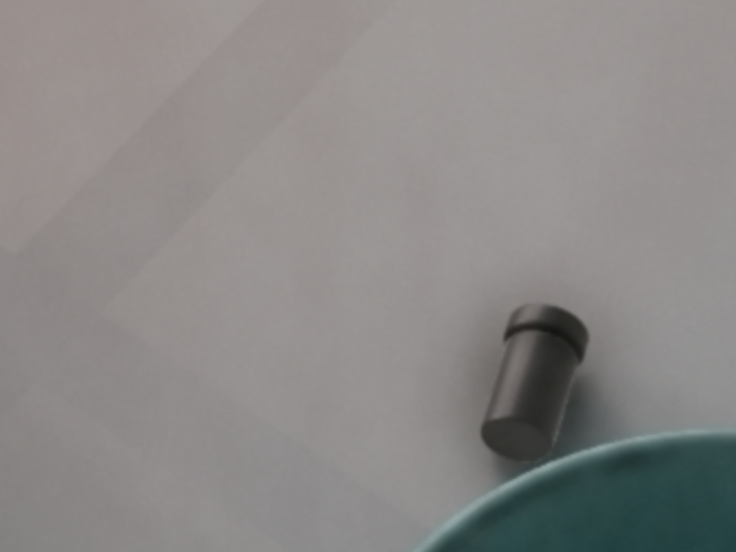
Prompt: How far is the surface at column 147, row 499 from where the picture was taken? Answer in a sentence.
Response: Relative to the camera, the surface at column 147, row 499 sits at a depth of 538 mm.

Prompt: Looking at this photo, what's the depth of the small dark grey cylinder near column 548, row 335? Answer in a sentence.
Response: Relative to the camera, the small dark grey cylinder near column 548, row 335 sits at a depth of 546 mm.

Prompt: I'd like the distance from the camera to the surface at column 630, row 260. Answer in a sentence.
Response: The z-distance from the camera to the surface at column 630, row 260 is 562 mm.

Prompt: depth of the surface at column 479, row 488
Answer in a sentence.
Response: The camera sees the surface at column 479, row 488 at a depth of 543 mm.

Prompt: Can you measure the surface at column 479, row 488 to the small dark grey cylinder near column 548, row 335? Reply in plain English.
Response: Straight-line distance, the surface at column 479, row 488 to the small dark grey cylinder near column 548, row 335: 18 mm.

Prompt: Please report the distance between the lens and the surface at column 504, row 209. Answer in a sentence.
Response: The surface at column 504, row 209 has a depth from the camera of 564 mm.

